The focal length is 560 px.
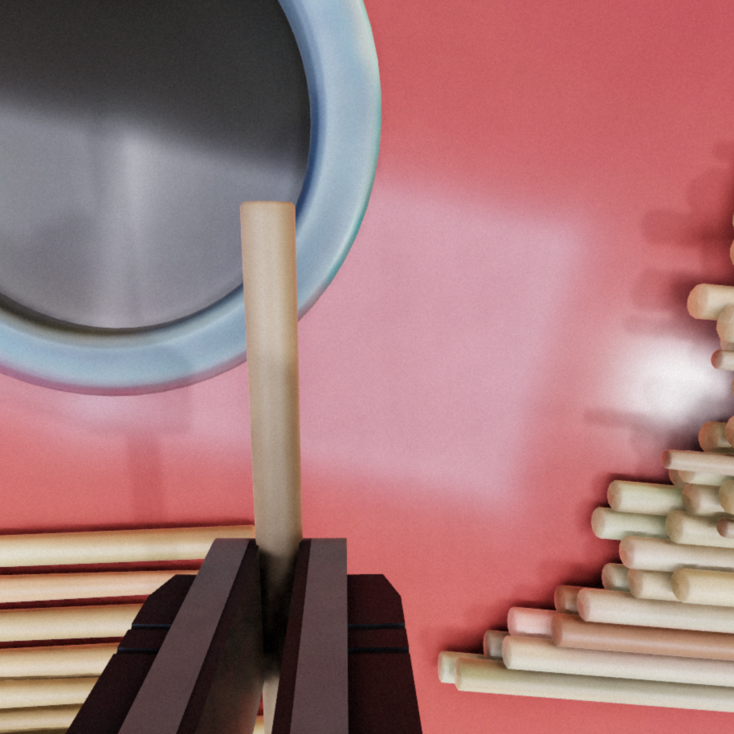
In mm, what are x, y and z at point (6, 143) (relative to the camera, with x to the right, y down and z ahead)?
(-81, -50, 126)

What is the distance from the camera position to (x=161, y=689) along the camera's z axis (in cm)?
5.3

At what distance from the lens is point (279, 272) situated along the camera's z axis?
0.07m

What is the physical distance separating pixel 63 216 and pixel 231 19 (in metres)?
0.06

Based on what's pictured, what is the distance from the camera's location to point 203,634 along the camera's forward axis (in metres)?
0.06

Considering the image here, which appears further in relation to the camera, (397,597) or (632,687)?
(632,687)

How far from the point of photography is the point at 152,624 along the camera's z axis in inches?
2.66

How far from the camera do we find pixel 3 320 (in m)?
0.13

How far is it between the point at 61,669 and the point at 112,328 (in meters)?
0.09

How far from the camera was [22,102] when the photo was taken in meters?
0.12

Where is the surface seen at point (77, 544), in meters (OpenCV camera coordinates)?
(-0.070, 0.043, 0.135)

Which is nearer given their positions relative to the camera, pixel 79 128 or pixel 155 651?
pixel 155 651

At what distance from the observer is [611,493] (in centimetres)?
14.2

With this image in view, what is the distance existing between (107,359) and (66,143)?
0.162 ft

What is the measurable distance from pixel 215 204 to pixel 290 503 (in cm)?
8.2

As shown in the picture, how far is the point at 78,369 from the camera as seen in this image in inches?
5.14
